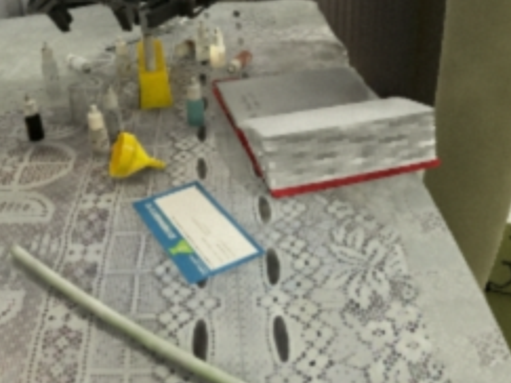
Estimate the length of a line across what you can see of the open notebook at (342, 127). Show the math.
True span ~ 24.1 cm
Opposite edges: (240, 139), (432, 117)
Span in pixels = sqrt((432 - 240)**2 + (139 - 117)**2) = 193 px
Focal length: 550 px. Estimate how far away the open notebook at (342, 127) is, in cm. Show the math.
Depth = focal length * true span / span in pixels = 550 * 24.1 / 193 = 68.7 cm
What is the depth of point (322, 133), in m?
0.592
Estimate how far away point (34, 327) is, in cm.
43.1
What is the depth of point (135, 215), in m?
0.566
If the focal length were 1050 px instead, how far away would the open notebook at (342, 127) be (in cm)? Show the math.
Depth = focal length * true span / span in pixels = 1050 * 24.1 / 193 = 131.1 cm
